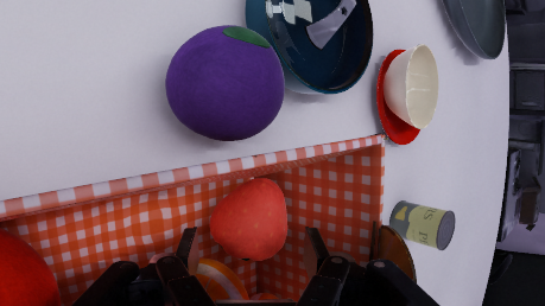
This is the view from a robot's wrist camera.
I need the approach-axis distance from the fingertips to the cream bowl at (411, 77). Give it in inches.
6.5
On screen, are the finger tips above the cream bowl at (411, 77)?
No.
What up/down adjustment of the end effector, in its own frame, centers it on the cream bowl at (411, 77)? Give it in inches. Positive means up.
4.0
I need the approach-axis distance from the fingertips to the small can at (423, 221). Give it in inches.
4.8
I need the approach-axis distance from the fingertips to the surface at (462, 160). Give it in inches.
10.7
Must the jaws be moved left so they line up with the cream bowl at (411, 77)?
No.
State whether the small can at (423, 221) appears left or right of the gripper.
right
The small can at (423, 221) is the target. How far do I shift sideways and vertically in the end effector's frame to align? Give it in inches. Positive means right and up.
[7.0, -1.7]
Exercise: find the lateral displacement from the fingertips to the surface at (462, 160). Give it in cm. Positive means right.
32.3
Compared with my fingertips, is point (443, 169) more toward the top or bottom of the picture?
Top.
